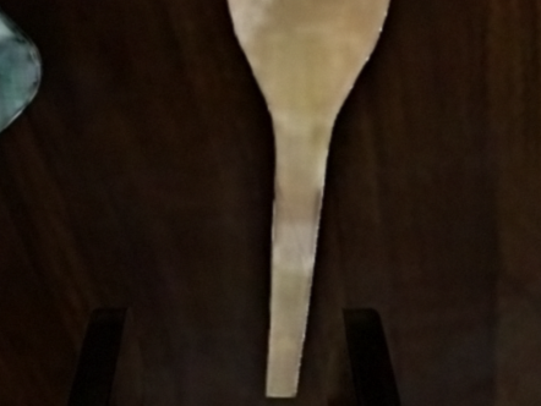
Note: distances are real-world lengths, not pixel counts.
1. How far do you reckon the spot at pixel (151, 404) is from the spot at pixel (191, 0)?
5 inches
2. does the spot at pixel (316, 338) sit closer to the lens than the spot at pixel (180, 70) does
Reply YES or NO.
NO
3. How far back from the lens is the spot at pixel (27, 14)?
5 inches
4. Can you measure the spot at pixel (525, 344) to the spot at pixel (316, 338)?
3 inches
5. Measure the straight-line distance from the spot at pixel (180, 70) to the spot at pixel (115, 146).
1 inch
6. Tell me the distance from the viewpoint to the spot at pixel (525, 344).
7 inches
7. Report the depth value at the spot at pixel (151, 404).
7 inches
